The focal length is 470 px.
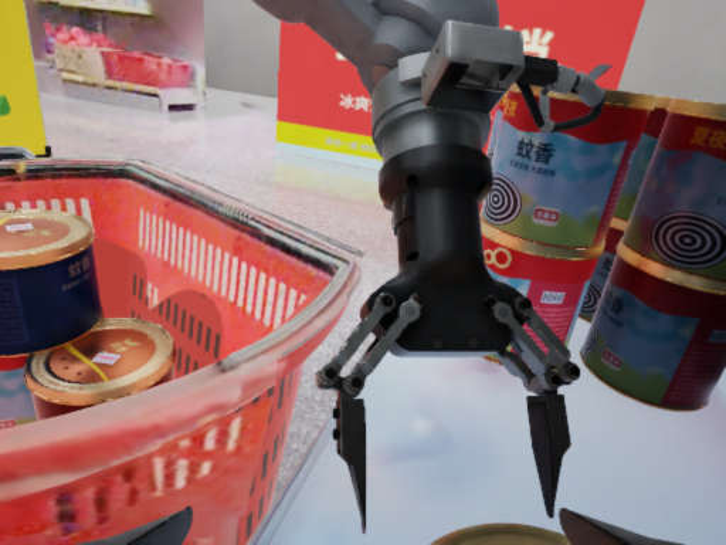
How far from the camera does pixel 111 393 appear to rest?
43.2 centimetres

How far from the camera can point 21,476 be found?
0.681 feet

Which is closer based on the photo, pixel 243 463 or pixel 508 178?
pixel 243 463

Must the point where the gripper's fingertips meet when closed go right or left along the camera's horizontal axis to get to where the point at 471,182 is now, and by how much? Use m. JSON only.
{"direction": "right", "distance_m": 0.057}

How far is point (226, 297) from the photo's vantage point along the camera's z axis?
0.526m

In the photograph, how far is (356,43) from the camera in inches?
11.71

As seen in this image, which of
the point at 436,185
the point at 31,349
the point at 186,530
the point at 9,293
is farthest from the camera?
the point at 31,349

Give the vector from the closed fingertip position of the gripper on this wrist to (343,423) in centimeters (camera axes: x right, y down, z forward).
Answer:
(-1.3, 0.7, 9.2)

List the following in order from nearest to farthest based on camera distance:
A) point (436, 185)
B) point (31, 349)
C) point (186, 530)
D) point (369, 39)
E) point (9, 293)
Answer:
1. point (186, 530)
2. point (436, 185)
3. point (369, 39)
4. point (9, 293)
5. point (31, 349)

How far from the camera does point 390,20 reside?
28.3 centimetres

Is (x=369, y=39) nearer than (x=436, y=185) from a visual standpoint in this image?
No

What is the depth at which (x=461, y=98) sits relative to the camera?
0.815ft

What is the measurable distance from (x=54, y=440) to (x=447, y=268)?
203mm

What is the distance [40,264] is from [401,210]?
36.7cm

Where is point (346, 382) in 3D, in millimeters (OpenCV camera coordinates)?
(-8, 54, 230)

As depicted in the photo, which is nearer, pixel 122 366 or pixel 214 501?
pixel 214 501

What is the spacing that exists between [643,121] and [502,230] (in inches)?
6.09

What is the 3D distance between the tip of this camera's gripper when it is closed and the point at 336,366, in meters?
0.101

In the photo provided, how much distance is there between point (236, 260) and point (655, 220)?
420 mm

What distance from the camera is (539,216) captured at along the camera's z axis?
0.449m

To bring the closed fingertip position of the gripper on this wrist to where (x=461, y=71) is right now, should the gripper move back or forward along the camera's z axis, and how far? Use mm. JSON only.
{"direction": "forward", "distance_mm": 94}

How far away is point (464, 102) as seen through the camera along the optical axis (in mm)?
252

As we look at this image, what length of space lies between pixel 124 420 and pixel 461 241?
19.1cm

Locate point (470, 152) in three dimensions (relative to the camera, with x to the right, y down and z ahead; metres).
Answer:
(0.059, -0.066, 0.259)

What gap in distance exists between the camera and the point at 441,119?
266mm

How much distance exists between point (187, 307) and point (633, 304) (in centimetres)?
49.9

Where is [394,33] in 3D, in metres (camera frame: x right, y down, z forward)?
(0.019, -0.143, 0.280)
